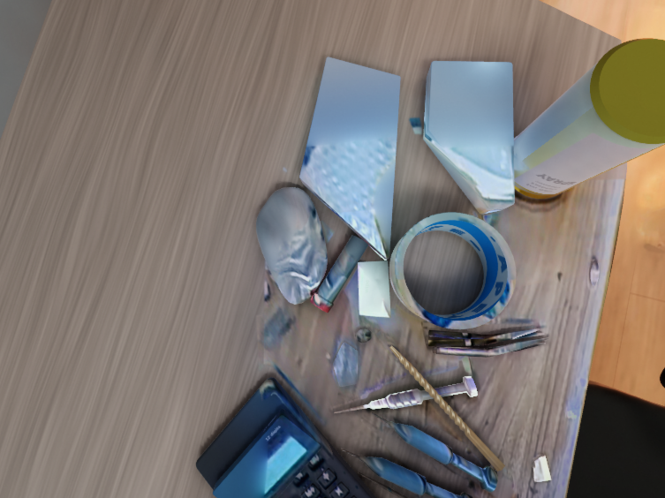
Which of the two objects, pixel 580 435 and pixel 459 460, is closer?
pixel 459 460

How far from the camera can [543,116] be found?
24.3cm

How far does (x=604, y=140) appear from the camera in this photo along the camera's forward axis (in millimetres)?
197

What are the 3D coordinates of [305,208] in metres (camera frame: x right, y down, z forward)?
(-0.026, -0.038, 0.297)

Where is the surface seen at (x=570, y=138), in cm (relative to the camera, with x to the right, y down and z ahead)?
(15.9, -7.4, 21.4)

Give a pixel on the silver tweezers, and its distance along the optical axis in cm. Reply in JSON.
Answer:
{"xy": [488, 353], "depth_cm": 28.0}

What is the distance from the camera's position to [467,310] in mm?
282

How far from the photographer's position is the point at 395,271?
25.2 centimetres

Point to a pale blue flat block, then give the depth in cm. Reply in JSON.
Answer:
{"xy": [365, 125], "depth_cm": 29.7}

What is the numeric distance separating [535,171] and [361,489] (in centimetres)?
30.2

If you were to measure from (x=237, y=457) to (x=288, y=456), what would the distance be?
48 millimetres

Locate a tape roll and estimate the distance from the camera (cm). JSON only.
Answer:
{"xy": [476, 316], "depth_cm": 24.7}

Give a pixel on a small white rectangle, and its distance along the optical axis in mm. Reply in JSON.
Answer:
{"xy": [376, 290], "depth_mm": 298}

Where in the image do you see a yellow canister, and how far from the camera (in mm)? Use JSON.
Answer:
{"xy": [558, 154], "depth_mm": 231}

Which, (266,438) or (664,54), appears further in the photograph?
(266,438)

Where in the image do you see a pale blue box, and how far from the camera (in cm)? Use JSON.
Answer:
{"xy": [462, 122], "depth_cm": 28.8}

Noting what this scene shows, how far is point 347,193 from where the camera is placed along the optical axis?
0.955ft

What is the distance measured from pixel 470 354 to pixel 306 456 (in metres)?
0.17

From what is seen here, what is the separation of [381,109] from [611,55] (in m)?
0.16

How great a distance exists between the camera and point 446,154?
0.29 m

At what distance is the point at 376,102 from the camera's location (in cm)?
29.9

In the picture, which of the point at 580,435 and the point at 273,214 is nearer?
the point at 273,214

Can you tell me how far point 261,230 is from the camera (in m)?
0.29
